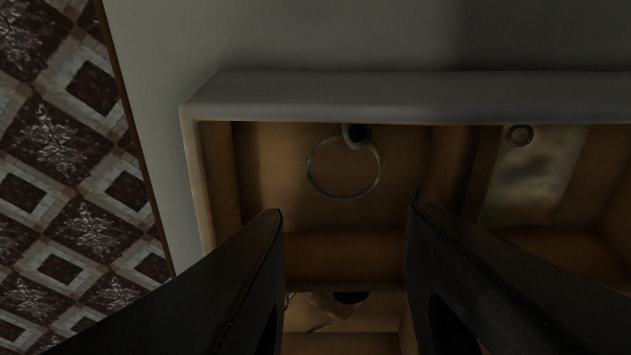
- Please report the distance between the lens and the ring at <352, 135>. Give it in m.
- roughly 0.083 metres
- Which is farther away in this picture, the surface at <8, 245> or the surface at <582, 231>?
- the surface at <8, 245>
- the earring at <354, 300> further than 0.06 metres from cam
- yes
